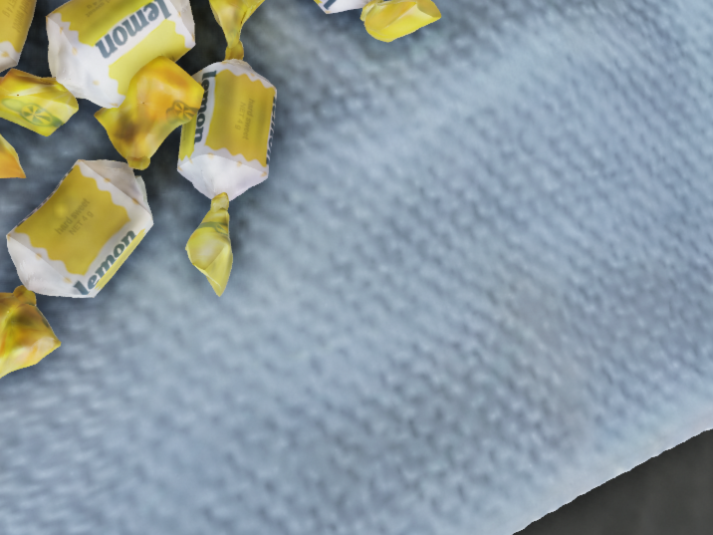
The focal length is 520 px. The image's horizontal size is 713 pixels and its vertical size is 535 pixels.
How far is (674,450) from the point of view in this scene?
132 millimetres

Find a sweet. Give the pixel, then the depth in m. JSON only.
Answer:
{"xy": [240, 154], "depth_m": 0.085}

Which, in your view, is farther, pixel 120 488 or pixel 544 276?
pixel 544 276

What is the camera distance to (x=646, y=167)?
0.426 feet

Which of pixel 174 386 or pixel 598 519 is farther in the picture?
pixel 598 519

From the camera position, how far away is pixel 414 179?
0.355 ft

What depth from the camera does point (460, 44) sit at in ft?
0.371

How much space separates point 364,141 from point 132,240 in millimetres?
49

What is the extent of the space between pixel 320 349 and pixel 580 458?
0.195 ft

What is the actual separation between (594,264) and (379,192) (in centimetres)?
5.4

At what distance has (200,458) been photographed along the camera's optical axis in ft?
0.302

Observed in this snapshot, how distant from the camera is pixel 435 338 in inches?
4.22

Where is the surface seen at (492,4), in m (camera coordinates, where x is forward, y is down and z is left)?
(0.116, -0.058, -0.030)

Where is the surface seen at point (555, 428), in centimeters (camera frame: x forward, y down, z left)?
(11.0, 3.4, -4.1)

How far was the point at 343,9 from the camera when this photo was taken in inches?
3.94

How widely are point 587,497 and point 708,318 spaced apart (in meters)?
0.051

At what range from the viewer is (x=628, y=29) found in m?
0.130
